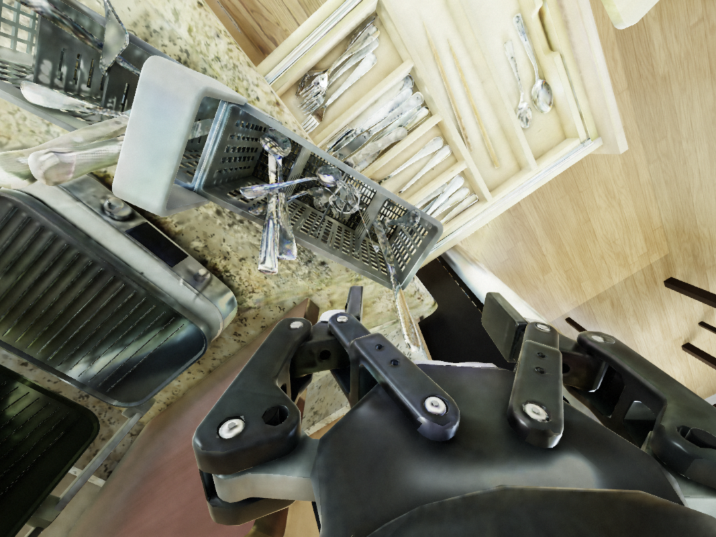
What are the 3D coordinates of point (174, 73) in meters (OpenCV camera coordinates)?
(-0.108, -0.117, 0.170)

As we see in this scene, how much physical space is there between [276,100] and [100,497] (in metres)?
0.663

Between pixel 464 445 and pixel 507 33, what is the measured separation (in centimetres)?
60.8

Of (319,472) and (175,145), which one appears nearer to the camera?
(319,472)

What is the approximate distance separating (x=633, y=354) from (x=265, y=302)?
1.563 ft

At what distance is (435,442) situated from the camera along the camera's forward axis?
0.212 feet

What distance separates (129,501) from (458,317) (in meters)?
0.534

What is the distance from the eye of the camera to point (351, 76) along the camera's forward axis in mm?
445

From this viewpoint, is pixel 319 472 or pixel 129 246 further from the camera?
pixel 129 246

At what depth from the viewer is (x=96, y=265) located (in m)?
0.361

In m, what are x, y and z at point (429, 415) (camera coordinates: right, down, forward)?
(0.018, 0.036, 0.064)

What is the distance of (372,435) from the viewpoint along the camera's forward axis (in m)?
0.067

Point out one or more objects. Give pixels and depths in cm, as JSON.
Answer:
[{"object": "brown chopstick", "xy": [433, 47], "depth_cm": 43.2}, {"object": "silver utensil", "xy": [407, 327], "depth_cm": 27.8}]

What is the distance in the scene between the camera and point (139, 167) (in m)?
0.190

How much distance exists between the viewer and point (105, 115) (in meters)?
0.288

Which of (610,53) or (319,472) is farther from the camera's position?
(610,53)

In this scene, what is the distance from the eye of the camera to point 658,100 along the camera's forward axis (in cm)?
115.4

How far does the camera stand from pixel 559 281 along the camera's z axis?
1522mm
